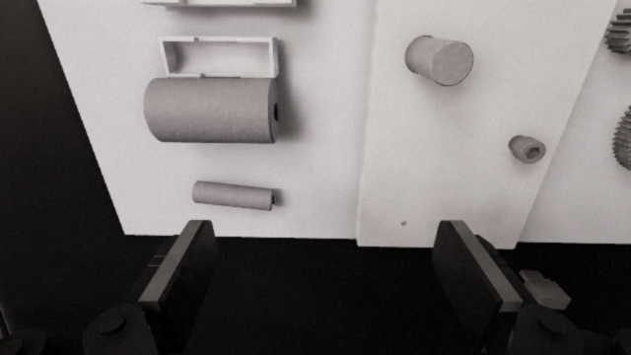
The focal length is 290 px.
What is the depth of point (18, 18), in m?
0.155
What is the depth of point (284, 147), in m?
0.179
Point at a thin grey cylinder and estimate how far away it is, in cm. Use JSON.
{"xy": [207, 189], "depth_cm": 18.0}
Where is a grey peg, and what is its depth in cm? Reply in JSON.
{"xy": [447, 65], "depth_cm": 10.8}
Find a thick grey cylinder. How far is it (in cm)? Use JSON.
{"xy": [175, 97], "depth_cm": 13.7}
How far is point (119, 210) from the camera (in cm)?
20.3
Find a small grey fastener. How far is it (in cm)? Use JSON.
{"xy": [525, 152], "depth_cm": 14.7}
